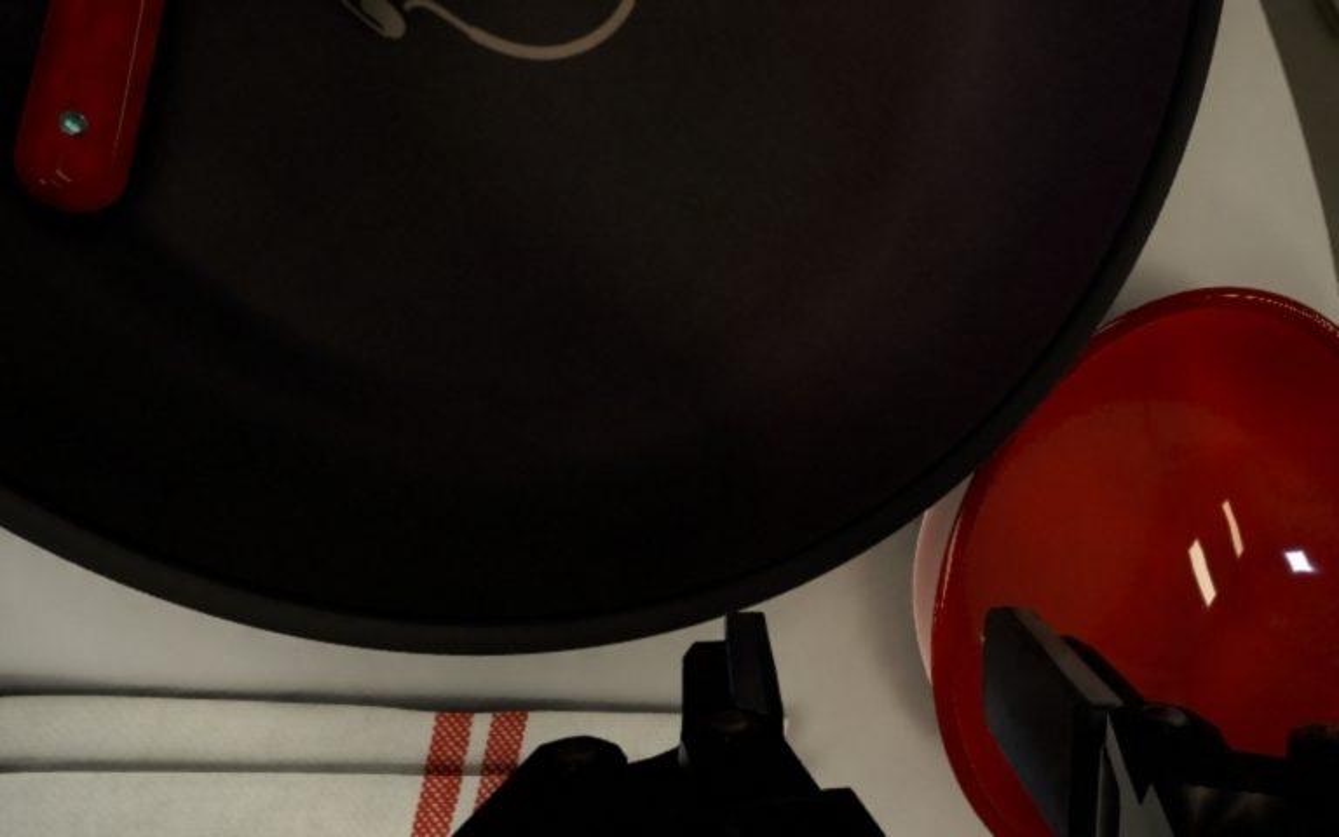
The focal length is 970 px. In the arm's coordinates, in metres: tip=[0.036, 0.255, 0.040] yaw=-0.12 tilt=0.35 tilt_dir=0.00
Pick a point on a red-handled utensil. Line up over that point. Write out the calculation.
Red-handled utensil: pixel (98, 42)
Where the gripper would land: (761, 583)
Error right in the image ≈ -0.121 m
Error up in the image ≈ 0.112 m
Image right, in the arm's axes = (cos(yaw), sin(yaw)) = (cos(-0.12), sin(-0.12)) = (0.993, -0.120)
Image up, in the arm's axes = (-sin(yaw), cos(yaw)) = (0.120, 0.993)
Move = error right · image right + error up · image up = -0.121 · (0.993, -0.120) + 0.112 · (0.120, 0.993) = (-0.107, 0.126) m
Goal = tip + move = (0.036, 0.255) + (-0.107, 0.126) = (-0.071, 0.381) m
Distance to move = √((-0.107)² + 0.126²) = 0.165 m
Lined up already (within 0.02 m)? 0.165 ≥ 0.02, so no
